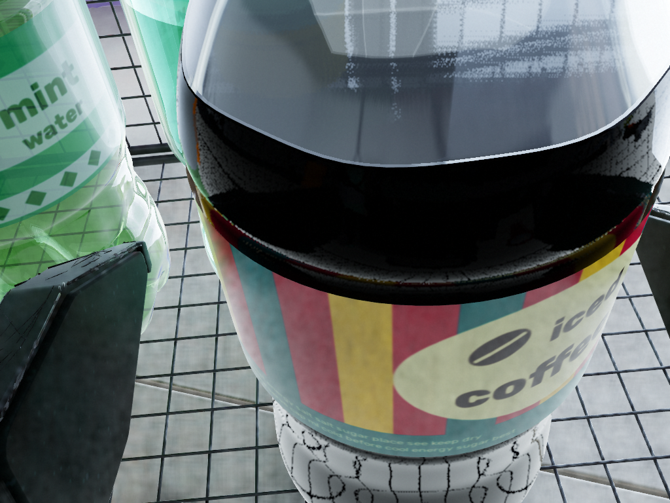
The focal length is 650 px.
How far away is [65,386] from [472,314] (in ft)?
0.157

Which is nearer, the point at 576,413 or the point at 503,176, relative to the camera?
the point at 503,176

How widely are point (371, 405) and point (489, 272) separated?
0.098 feet

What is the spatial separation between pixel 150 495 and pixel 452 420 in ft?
0.382

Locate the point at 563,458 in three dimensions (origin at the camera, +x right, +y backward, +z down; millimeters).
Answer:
(61, -175, 55)

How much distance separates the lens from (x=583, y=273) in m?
0.073

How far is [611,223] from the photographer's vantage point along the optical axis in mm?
69

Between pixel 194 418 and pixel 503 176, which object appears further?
pixel 194 418

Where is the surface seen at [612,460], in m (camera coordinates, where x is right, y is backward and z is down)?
(0.070, -0.165, 0.053)

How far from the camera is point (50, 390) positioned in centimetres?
7.3

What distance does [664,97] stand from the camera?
0.068 m

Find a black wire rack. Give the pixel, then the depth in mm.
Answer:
[158, 160], 259 mm

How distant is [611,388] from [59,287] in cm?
16.0

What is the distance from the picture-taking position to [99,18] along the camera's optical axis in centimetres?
36.7

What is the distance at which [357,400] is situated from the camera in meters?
0.088

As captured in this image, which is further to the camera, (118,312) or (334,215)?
(118,312)

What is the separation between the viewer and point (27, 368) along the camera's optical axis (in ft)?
0.231

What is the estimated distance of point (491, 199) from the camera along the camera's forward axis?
0.062 metres
